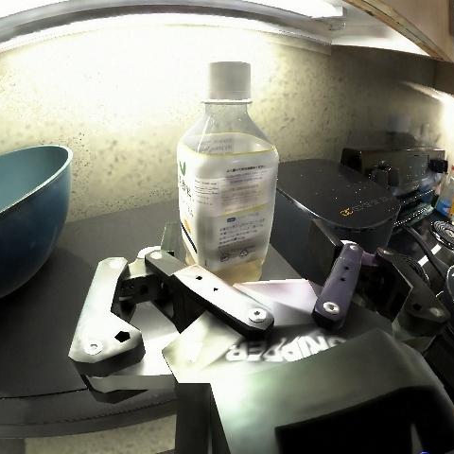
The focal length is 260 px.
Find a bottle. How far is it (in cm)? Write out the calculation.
Location: (227, 244)
Edges: (178, 191), (275, 193)
Apparent span = sqrt((275 - 178)^2 + (193 - 191)^2) = 97 px
True span ≈ 6.5 cm
Distance = focal length * true span / apparent span = 260 * 6.5 / 97 = 17.4 cm
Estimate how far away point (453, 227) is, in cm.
69.0
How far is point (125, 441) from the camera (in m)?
0.19
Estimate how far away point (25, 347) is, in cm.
19.9
